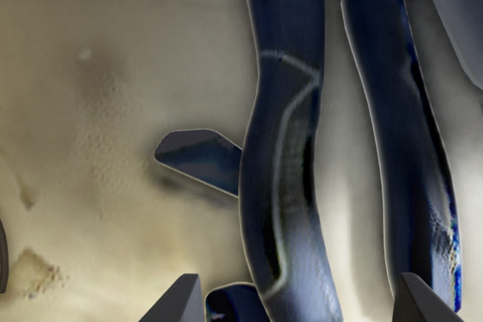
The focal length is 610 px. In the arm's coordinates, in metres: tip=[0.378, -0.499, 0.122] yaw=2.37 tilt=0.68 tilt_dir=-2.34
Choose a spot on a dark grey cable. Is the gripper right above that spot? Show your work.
Dark grey cable: at (2, 287)
Spot straight below the gripper: (295, 279)
Offset right in the image ≈ -0.089 m
Offset up in the image ≈ -0.004 m
Image right, in the arm's axes = (cos(yaw), sin(yaw)) = (cos(2.37), sin(2.37)) = (-0.717, 0.697)
Image up, in the arm's axes = (-sin(yaw), cos(yaw)) = (-0.697, -0.717)
Move = offset right * image right + offset up * image up = -0.089 * (-0.717, 0.697) + (-0.004) * (-0.697, -0.717) = (0.067, -0.059) m
Goal = tip + move = (0.378, -0.499) + (0.067, -0.059) = (0.445, -0.558) m
Length of the move = sqrt(0.067^2 + (-0.059)^2) = 0.089 m
Lined up (within 0.02 m)? 0.089 >= 0.02, so no
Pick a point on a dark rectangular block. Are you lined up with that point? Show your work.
Dark rectangular block: at (179, 153)
Spot straight below the gripper: (295, 279)
Offset right in the image ≈ -0.035 m
Offset up in the image ≈ 0.036 m
Image right, in the arm's axes = (cos(yaw), sin(yaw)) = (cos(2.37), sin(2.37)) = (-0.717, 0.697)
Image up, in the arm's axes = (-sin(yaw), cos(yaw)) = (-0.697, -0.717)
Move = offset right * image right + offset up * image up = -0.035 * (-0.717, 0.697) + 0.036 * (-0.697, -0.717) = (0.000, -0.050) m
Goal = tip + move = (0.378, -0.499) + (0.000, -0.050) = (0.378, -0.549) m
Length of the move = sqrt(0.000^2 + (-0.050)^2) = 0.050 m
Lined up (within 0.02 m)? 0.050 >= 0.02, so no
